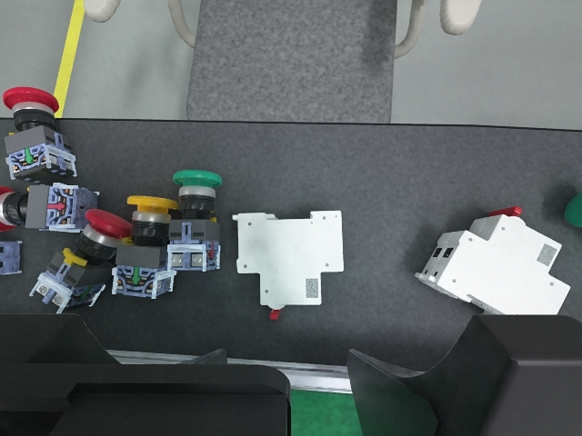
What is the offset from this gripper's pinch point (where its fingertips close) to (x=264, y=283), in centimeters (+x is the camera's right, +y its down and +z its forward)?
(-1.8, -2.5, 5.9)

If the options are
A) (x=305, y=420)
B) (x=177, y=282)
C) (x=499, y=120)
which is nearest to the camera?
(x=305, y=420)

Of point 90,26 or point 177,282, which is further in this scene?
point 90,26

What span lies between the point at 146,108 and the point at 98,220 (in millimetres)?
1039

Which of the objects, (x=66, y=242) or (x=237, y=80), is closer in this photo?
(x=66, y=242)

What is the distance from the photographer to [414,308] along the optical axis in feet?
0.785

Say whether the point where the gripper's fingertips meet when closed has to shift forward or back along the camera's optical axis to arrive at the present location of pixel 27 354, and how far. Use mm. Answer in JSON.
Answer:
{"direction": "back", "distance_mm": 109}

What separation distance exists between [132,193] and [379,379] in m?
0.257

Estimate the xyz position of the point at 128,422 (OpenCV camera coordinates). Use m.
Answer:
(-0.021, 0.026, 0.036)

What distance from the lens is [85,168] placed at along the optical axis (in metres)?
0.273

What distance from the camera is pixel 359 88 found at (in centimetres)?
55.2

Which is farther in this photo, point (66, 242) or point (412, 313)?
point (66, 242)

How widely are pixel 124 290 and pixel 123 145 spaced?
0.137m

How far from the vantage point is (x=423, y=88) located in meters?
1.029

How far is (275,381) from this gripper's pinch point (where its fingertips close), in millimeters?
124

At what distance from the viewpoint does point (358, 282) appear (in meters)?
0.244

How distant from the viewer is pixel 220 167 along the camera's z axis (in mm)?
265

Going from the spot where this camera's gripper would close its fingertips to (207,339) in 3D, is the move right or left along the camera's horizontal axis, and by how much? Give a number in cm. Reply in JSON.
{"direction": "left", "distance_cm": 7.0}

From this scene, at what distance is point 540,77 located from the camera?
1.006m

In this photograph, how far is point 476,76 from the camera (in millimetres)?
1021

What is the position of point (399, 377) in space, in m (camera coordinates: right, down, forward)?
(0.033, 0.048, 0.087)

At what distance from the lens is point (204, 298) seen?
252mm

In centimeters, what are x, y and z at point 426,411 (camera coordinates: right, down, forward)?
(3.2, 4.7, 6.9)

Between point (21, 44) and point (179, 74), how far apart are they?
680 mm

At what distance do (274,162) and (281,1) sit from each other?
1.663 ft

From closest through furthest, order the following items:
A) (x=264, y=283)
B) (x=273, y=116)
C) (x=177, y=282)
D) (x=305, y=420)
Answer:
(x=305, y=420) → (x=264, y=283) → (x=177, y=282) → (x=273, y=116)

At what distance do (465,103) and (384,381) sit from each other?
1.179 metres
